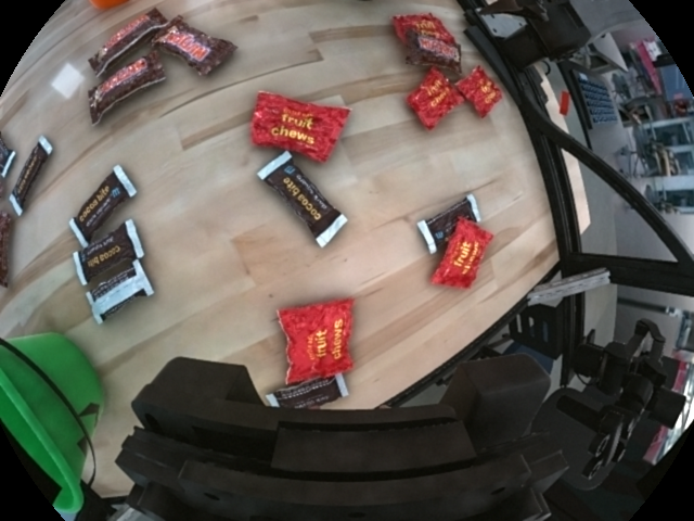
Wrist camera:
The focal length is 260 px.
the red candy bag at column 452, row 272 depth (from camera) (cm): 25.8
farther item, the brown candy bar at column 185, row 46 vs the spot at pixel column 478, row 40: spot at pixel column 478, row 40
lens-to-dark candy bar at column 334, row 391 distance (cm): 23.3
